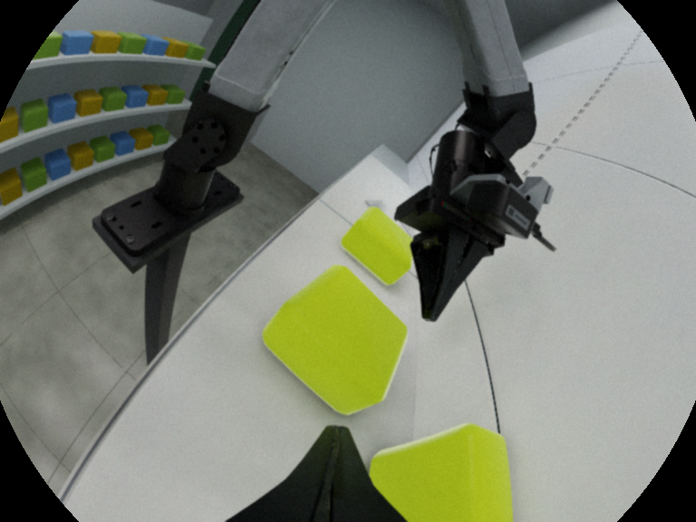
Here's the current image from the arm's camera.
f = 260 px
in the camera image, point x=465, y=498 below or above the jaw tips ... below
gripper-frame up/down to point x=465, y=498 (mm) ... down 99
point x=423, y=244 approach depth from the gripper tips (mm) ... 179
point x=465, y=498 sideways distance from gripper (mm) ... right 80
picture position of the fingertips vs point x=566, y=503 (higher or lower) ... higher
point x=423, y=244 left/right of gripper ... right
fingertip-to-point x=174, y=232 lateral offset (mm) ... left 184
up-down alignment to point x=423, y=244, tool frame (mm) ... up 54
